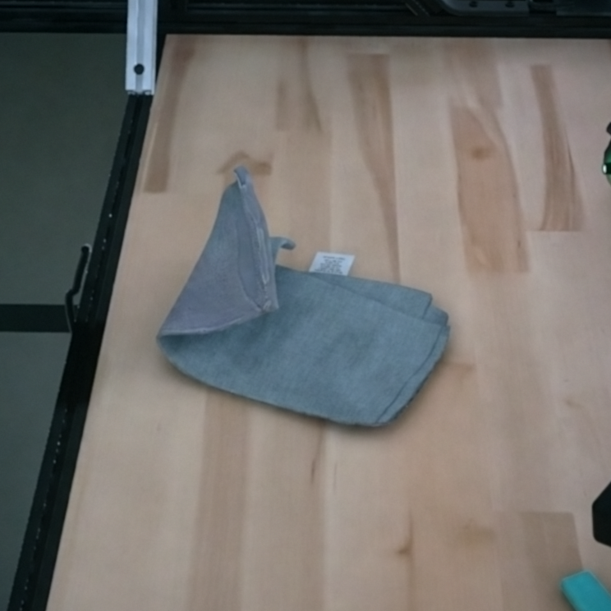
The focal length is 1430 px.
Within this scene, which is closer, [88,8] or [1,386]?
[88,8]

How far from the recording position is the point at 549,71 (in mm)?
1153

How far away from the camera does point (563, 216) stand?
992mm

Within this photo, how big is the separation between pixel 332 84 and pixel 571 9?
0.219 m

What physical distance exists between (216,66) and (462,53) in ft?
0.667

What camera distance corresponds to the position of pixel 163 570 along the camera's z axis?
2.424 feet

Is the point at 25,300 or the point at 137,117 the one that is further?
the point at 25,300

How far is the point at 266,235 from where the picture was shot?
86.0cm

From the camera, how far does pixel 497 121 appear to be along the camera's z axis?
1092 millimetres

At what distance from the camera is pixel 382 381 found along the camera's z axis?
84.6cm

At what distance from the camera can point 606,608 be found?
0.709 m

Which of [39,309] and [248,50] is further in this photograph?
[39,309]

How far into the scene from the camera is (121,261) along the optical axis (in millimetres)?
951

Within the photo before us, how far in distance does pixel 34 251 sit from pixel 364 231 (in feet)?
4.889

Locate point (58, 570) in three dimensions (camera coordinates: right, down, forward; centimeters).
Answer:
(-12.8, 13.7, 73.9)

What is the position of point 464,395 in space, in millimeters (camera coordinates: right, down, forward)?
(94, 53, 845)

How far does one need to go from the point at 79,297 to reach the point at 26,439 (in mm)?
330
